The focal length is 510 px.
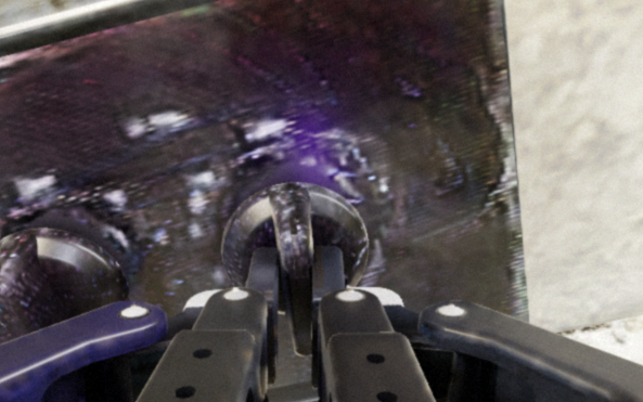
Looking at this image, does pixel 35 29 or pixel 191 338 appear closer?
pixel 191 338

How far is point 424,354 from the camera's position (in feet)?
0.302

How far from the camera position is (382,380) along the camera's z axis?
2.54 inches

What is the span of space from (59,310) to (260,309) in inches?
3.48

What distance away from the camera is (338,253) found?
0.136 m

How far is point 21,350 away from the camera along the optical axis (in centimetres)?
7.8

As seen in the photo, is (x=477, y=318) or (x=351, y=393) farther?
(x=477, y=318)

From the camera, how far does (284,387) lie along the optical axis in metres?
0.196

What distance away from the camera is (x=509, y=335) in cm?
8.4

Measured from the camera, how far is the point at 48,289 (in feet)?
0.484

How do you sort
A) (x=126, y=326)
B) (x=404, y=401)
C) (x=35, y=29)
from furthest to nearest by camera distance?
1. (x=35, y=29)
2. (x=126, y=326)
3. (x=404, y=401)

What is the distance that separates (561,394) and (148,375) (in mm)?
67

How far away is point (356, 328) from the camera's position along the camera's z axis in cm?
8.6

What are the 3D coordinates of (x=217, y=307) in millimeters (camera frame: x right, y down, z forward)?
(-19, 19, 93)

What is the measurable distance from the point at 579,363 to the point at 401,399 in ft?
0.104

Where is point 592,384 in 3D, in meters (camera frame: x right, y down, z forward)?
(0.037, 0.025, 0.071)

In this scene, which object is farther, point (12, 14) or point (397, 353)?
point (12, 14)

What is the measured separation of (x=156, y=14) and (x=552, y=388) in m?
0.126

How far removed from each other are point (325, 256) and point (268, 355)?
1.26 inches

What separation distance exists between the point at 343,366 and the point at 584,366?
36 mm

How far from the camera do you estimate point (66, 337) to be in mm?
83

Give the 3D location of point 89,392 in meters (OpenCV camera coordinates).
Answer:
(-0.043, 0.036, 0.095)

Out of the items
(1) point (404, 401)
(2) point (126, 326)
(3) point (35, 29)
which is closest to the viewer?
(1) point (404, 401)
